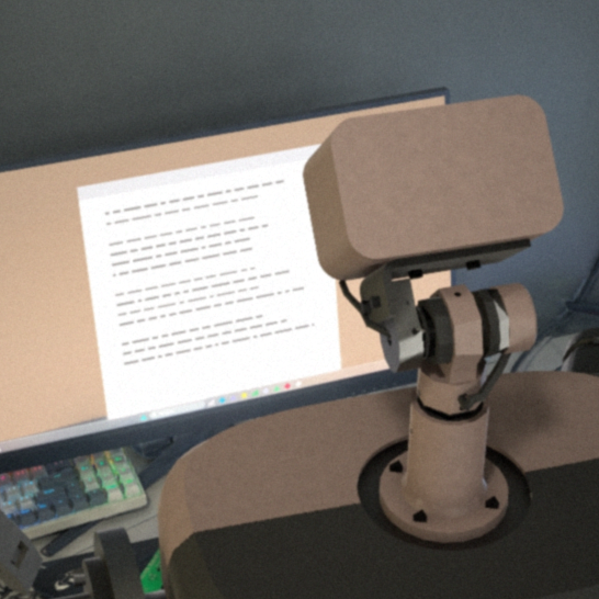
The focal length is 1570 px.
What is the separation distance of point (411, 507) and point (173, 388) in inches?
32.89

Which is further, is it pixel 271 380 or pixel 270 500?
pixel 271 380

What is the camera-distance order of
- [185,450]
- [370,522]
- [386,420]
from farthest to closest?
[185,450], [386,420], [370,522]

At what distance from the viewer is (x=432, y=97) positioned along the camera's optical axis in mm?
1607

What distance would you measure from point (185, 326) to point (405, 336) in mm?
880

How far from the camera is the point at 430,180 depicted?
745mm

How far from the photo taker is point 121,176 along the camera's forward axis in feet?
5.02

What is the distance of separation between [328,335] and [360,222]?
0.94m

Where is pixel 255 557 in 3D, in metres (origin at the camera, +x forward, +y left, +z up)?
(0.793, 0.022, -0.130)

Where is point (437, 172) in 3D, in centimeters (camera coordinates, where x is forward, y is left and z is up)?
(74.6, -6.5, 6.0)

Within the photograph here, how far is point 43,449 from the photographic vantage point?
1.61 m

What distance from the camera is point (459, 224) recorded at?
745 millimetres

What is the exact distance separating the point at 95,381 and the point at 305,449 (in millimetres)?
773

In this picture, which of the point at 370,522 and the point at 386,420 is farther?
the point at 386,420

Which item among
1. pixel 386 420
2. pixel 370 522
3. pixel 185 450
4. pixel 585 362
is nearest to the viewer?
pixel 370 522

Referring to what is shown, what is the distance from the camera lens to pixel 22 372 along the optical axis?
157.4 cm

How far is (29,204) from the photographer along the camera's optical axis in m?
1.51

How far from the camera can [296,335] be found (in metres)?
1.66

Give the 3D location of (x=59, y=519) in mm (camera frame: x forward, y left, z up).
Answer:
(1646, 251, -231)

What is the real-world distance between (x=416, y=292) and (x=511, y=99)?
0.93 m

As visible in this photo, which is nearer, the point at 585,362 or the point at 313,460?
the point at 313,460

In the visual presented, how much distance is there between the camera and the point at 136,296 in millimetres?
1584

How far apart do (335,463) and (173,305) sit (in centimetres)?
76.8
